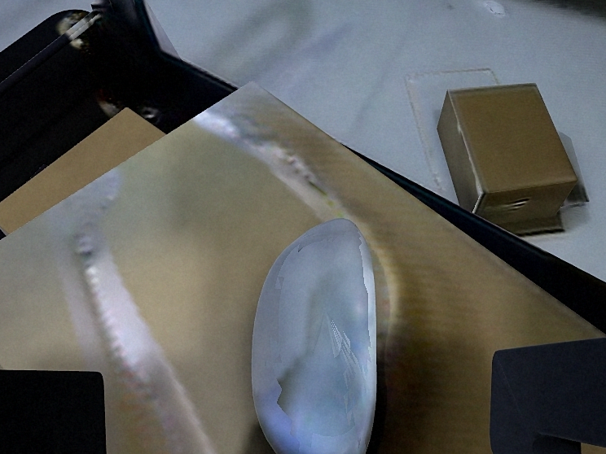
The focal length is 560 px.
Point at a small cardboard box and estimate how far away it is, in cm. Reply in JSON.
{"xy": [510, 181], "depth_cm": 59.0}
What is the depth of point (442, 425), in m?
0.123
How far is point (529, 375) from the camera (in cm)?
6.7
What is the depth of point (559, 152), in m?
0.610
